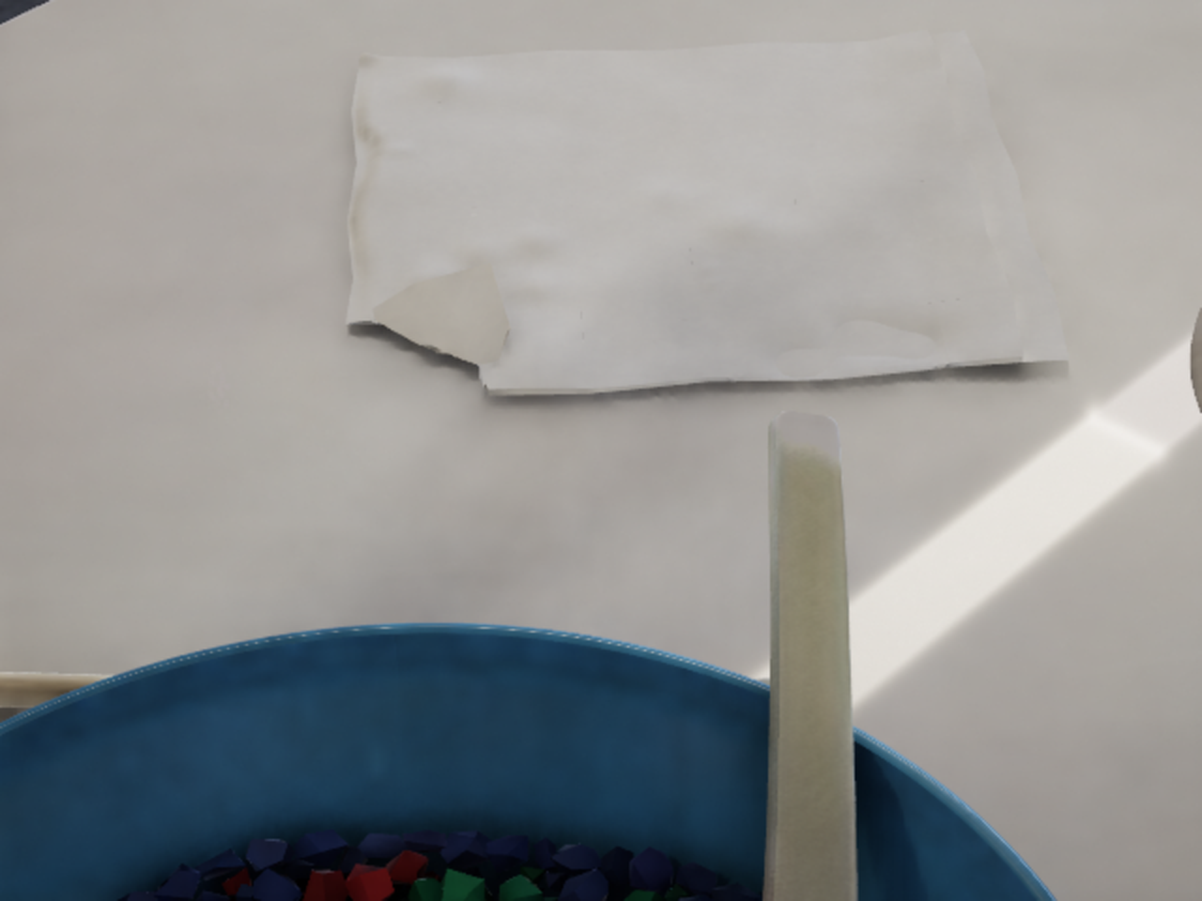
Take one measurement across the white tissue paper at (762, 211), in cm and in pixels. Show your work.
Physical size ≈ 13.5 cm
Endpoints: (347, 228), (1021, 201)
Size in the image = sqrt((1021 - 347)^2 + (228 - 201)^2) = 675 px
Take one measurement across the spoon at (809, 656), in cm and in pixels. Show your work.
Physical size ≈ 1.1 cm
Endpoints: (770, 656), (850, 656)
Size in the image = 850 - 770 = 80 px
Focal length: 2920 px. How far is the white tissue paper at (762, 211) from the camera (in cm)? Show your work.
Distance from the camera = focal length * physical size / size in the image = 2920 * 13.5 / 675 = 58.4 cm
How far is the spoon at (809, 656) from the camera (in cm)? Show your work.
Distance from the camera = focal length * physical size / size in the image = 2920 * 1.1 / 80 = 40.2 cm
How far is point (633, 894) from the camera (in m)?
0.388
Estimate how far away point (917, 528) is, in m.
0.508
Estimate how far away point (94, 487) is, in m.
0.526
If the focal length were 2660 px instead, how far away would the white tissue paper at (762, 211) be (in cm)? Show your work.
Distance from the camera = focal length * physical size / size in the image = 2660 * 13.5 / 675 = 53.2 cm
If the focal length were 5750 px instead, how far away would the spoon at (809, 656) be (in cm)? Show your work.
Distance from the camera = focal length * physical size / size in the image = 5750 * 1.1 / 80 = 79.1 cm
